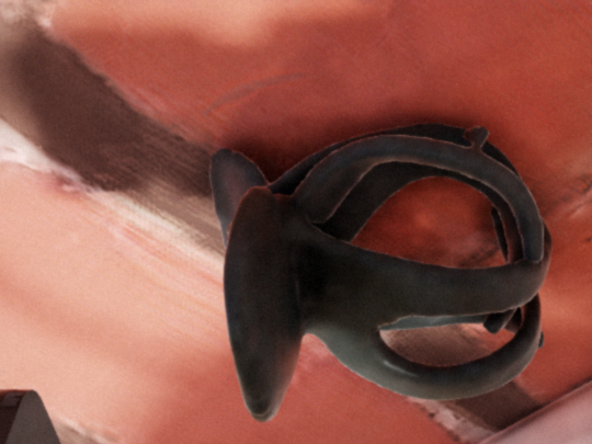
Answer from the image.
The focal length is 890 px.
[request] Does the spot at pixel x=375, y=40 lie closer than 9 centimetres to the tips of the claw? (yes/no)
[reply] yes
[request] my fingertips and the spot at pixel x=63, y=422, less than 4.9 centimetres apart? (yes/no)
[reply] no
